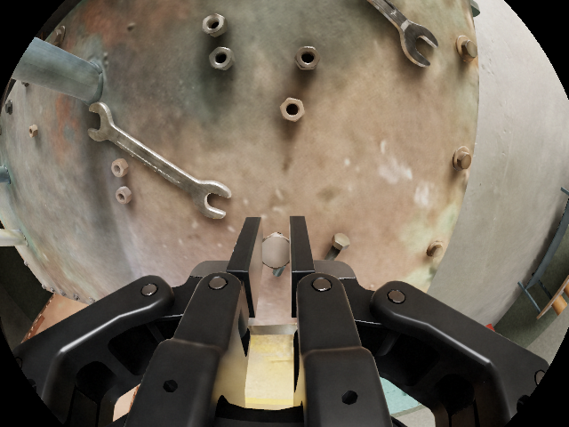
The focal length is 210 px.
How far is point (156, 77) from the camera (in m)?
0.111
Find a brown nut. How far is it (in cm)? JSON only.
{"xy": [288, 116], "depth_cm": 12.4}
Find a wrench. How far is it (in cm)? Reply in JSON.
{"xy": [148, 155], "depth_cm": 13.9}
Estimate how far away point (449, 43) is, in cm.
8.9
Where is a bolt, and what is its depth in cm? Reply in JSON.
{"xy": [277, 247], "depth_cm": 9.0}
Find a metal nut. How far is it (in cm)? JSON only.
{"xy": [215, 55], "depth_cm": 10.1}
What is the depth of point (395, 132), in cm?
13.5
